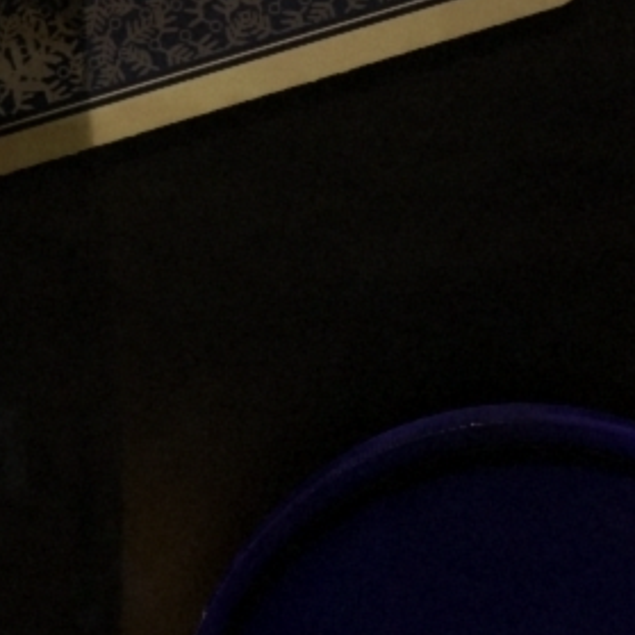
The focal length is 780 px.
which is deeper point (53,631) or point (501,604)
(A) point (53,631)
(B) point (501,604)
(A)
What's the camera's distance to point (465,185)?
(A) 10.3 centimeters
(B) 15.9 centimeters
(A)
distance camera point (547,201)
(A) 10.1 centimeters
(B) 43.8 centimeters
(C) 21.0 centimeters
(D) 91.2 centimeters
(A)
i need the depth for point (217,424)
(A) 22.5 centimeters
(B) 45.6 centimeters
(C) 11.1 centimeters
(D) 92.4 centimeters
(C)
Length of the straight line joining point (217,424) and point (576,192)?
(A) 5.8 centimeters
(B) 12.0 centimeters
(A)
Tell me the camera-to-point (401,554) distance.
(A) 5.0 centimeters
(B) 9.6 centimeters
(B)
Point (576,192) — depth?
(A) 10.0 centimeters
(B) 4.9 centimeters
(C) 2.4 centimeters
(A)
